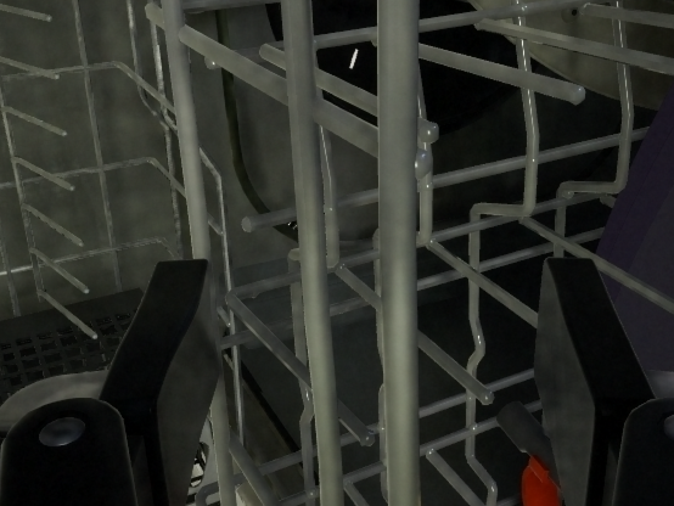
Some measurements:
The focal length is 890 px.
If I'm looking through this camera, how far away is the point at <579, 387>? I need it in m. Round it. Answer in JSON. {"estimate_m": 0.10}
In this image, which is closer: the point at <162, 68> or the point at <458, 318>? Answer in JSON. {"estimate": "point at <162, 68>"}
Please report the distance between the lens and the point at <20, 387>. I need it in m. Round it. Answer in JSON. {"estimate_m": 0.51}
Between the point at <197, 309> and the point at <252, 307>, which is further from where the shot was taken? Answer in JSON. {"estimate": "point at <252, 307>"}
